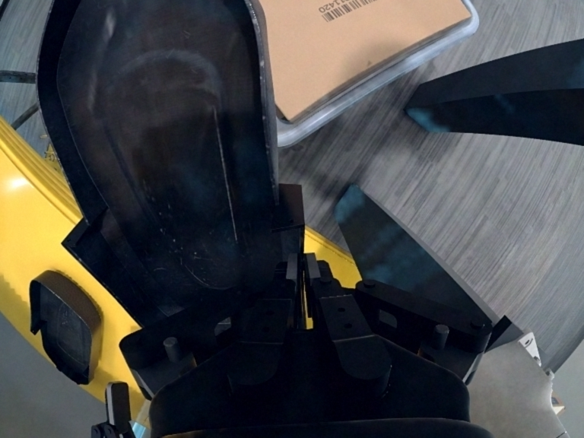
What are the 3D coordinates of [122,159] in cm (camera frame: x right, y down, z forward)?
(-10.2, -3.6, 13.2)

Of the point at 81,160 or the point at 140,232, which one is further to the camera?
the point at 140,232

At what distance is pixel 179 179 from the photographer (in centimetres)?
14.8

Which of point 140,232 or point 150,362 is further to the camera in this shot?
point 140,232

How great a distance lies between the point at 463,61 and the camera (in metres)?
0.822

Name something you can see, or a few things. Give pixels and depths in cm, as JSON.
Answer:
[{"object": "black plastic housing", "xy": [60, 328], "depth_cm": 31.7}]

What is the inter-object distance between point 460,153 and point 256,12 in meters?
1.164

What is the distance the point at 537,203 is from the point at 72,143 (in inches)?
68.50

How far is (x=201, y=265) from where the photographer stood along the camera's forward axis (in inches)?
7.62

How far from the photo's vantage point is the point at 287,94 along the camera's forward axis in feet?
1.230

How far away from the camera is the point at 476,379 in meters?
0.196

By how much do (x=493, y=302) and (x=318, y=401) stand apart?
1719 millimetres

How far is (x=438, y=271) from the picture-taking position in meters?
0.348

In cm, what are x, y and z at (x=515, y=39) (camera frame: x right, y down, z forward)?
(111.9, -89.9, 74.4)

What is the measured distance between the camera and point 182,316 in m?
0.086

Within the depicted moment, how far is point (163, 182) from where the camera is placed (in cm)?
14.7

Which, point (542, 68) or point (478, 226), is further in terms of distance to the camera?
point (478, 226)

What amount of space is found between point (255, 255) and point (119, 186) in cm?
10.6
